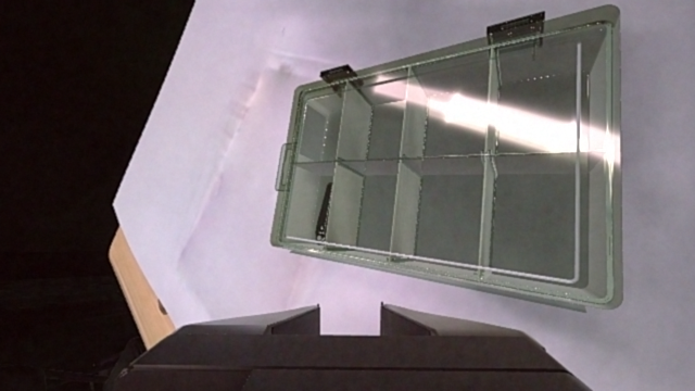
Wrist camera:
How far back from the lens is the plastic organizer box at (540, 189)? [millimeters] The camera is 125 millimeters from the plastic organizer box at (540, 189).
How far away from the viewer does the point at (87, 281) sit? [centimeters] Close to 110.9 centimeters.
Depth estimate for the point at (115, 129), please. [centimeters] The point at (115, 129) sits about 103.8 centimeters away.
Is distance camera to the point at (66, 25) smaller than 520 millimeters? No.
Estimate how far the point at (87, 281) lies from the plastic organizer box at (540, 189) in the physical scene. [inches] I'd say 61.2 inches.
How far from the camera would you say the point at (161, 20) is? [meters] 1.010 meters or so.
